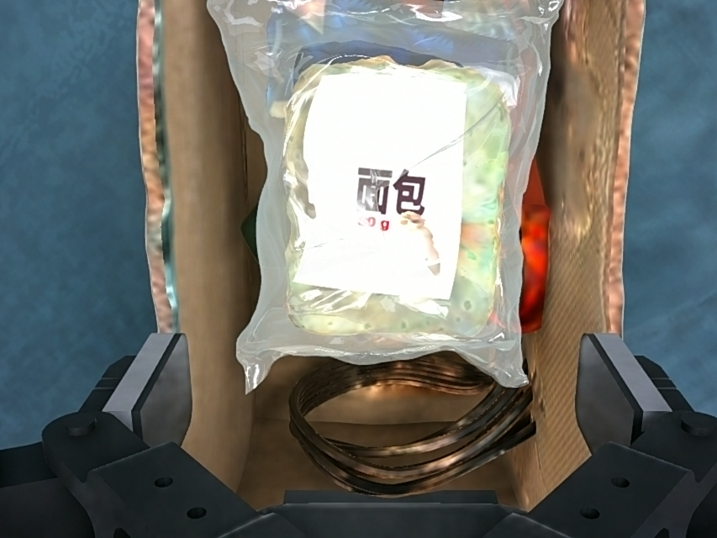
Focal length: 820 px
**how far apart the plastic wrapped bread at pixel (367, 204) and the point at (657, 427)
Options: 13.5 cm | 6.8 cm | 3.5 cm**
13.5 cm

**Straight-line distance, the point at (466, 487) to the dark coiled cord at pixel (439, 378)?
Options: 19.4 cm | 10.6 cm | 5.7 cm | 3.1 cm**
5.7 cm

**So which is further, the plastic wrapped bread at pixel (367, 204) or the dark coiled cord at pixel (439, 378)?
Options: the dark coiled cord | the plastic wrapped bread**
the dark coiled cord

**which one closer to camera, the point at (506, 506) or the point at (466, 487)?
Options: the point at (466, 487) | the point at (506, 506)**
the point at (506, 506)

**What's the camera's distance to the point at (657, 427)?
Options: 23.9 cm | 13.3 cm | 76.6 cm | 42.8 cm**
13.3 cm

**Of the point at (504, 471) and the point at (661, 445), which has the smaller depth?
Options: the point at (661, 445) | the point at (504, 471)**
the point at (661, 445)

